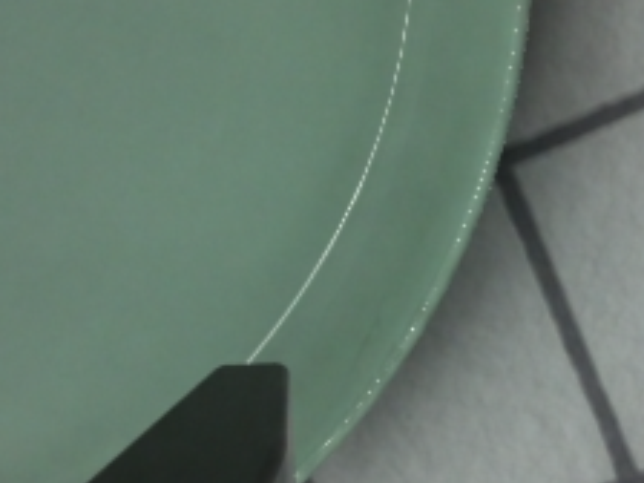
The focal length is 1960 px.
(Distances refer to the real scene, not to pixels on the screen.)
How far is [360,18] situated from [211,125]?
0.022 metres

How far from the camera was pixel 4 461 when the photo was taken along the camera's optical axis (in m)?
0.250

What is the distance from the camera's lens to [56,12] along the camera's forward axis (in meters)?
0.236

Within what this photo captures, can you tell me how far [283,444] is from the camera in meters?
0.096

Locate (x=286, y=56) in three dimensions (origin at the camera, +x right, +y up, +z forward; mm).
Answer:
(-4, 22, 237)

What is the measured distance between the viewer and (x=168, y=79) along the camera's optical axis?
0.781 ft

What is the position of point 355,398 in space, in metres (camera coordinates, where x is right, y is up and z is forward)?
(0.004, -0.018, 0.230)

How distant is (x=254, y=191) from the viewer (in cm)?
24.1

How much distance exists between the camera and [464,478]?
0.255 m

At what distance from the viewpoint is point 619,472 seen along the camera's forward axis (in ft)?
0.836

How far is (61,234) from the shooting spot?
0.243 metres

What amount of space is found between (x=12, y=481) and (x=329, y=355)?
45 mm

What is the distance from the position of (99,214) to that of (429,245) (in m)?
0.042

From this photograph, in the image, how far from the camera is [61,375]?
24.7 cm

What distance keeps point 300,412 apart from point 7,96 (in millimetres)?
52

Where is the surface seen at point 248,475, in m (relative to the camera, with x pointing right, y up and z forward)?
(-0.003, -0.011, 0.091)
